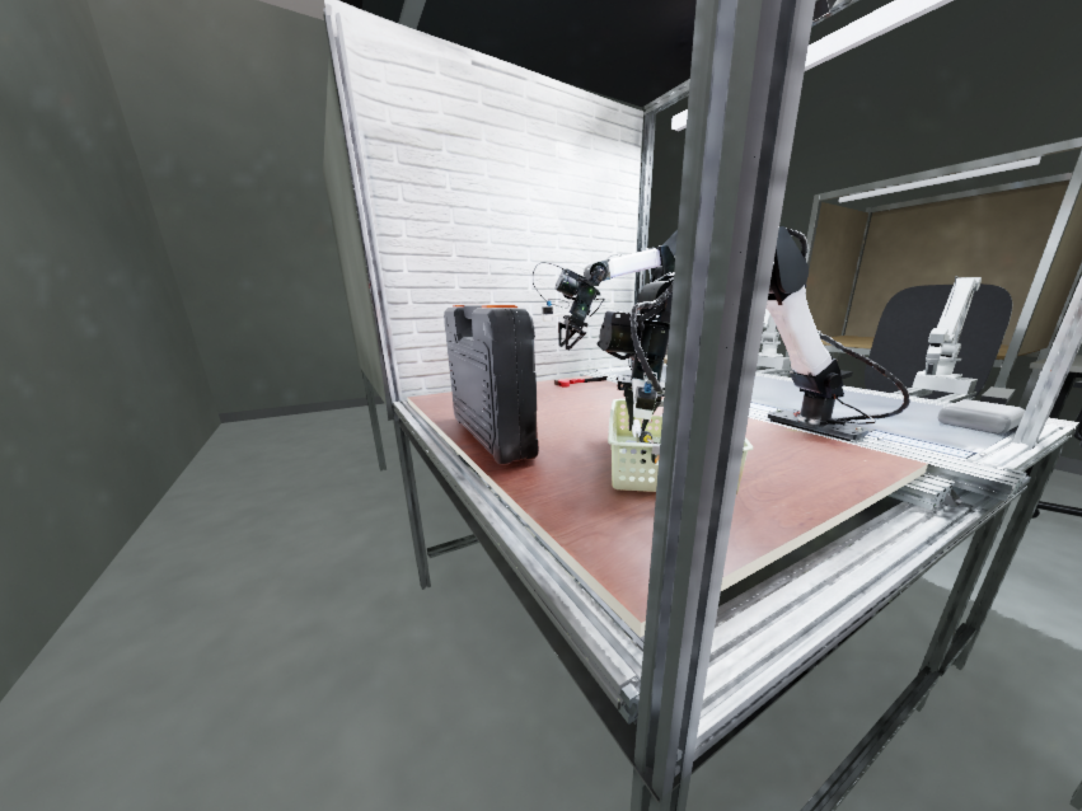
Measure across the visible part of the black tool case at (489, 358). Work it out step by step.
Physical size ~ 27.2 cm
Opposite edges: (488, 305), (493, 458)
Apparent size = sqrt((493 - 488)**2 + (458 - 305)**2) = 153 px
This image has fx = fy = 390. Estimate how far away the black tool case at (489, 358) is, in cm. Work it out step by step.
Depth = focal length * physical size / apparent size = 390 * 27.2 / 153 = 69.3 cm
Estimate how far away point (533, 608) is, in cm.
49.8
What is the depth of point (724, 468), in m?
0.227
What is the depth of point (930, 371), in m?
1.160
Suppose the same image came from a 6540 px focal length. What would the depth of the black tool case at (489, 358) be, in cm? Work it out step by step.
Depth = focal length * physical size / apparent size = 6540 * 27.2 / 153 = 1162.7 cm
